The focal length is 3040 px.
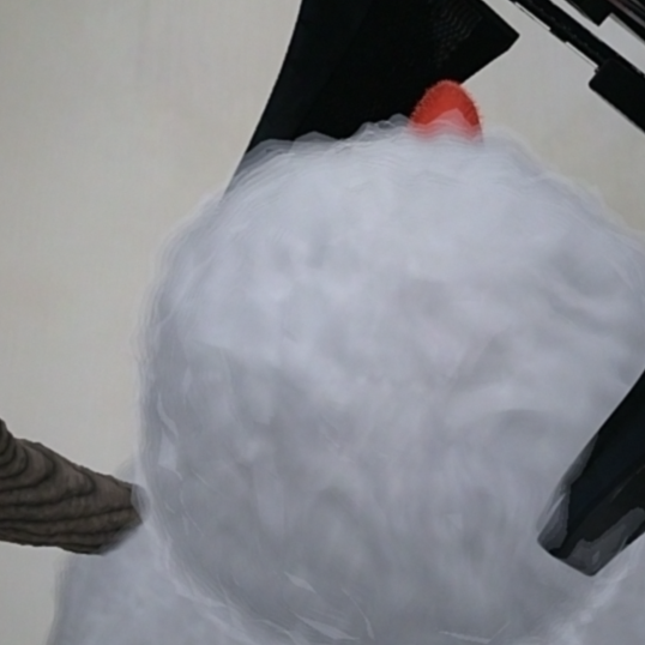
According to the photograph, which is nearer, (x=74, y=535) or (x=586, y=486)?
(x=586, y=486)

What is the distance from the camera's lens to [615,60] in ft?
1.919

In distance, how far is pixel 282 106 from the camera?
1.987ft

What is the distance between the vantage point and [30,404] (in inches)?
33.25

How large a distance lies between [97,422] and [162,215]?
0.086m

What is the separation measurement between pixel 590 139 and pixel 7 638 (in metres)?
0.259

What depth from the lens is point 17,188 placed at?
2.973 feet

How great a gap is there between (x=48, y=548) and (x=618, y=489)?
28.4 cm

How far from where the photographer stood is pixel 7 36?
955mm

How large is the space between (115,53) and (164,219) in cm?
7.7

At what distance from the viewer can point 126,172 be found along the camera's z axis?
0.913 m

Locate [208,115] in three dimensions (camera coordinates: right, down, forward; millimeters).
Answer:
(-35, -64, 933)

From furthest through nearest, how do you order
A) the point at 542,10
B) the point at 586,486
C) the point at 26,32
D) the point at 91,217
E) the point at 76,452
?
the point at 26,32 > the point at 91,217 > the point at 76,452 > the point at 542,10 > the point at 586,486

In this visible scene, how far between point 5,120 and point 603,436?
16.07 inches

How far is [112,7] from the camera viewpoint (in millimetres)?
967

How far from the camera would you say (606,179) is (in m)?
0.920

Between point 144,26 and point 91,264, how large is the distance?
10.9 centimetres

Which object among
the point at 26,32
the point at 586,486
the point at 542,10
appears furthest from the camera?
the point at 26,32

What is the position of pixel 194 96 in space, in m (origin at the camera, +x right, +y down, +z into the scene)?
(-0.039, -0.070, 0.939)

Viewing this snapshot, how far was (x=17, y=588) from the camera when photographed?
2.618 feet

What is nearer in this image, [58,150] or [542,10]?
[542,10]

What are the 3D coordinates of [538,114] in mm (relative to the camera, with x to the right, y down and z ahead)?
(67, -64, 939)

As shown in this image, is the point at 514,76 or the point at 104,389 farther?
the point at 514,76
